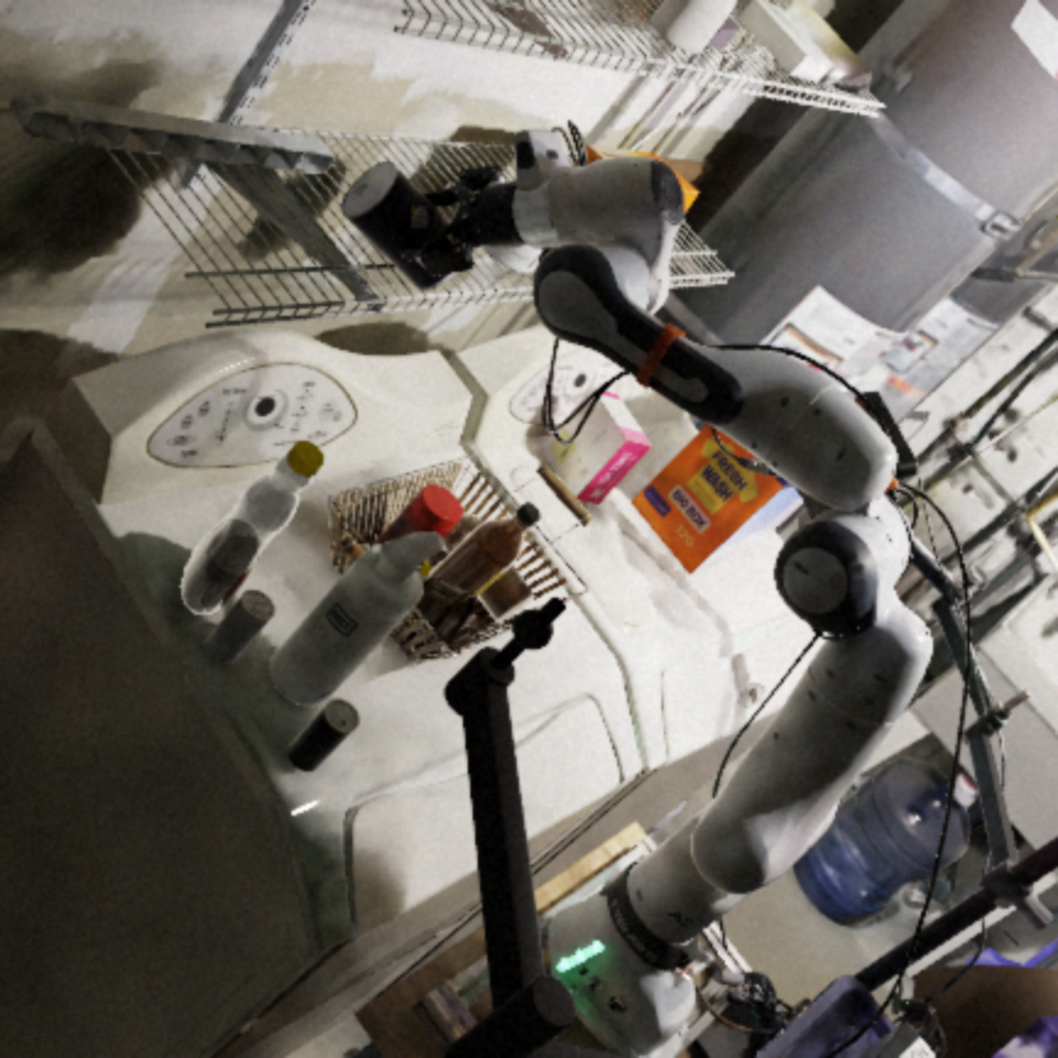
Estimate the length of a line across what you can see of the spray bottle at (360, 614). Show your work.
Physical size ~ 8.0 cm
Edges: (330, 588), (386, 636)
Size in pixels = sqrt((386 - 330)**2 + (636 - 588)**2) = 74 px
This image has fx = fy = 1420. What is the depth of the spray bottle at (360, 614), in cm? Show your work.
Distance from the camera = focal length * physical size / size in pixels = 1420 * 8.0 / 74 = 153.5 cm
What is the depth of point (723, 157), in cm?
296.3
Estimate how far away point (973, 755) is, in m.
1.971
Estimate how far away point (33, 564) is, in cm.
168.8
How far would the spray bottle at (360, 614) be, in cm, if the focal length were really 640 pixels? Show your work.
Distance from the camera = focal length * physical size / size in pixels = 640 * 8.0 / 74 = 69.2 cm
